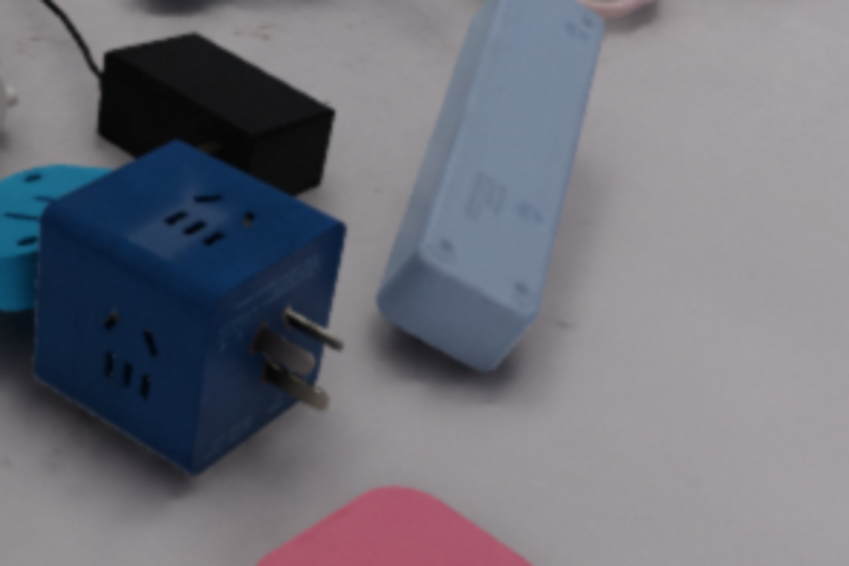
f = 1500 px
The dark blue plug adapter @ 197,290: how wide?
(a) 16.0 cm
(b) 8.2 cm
b
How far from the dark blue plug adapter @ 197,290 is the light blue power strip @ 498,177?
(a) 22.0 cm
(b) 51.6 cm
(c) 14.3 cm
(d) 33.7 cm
c
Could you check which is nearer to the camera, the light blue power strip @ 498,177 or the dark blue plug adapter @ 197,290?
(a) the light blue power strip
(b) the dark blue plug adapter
b
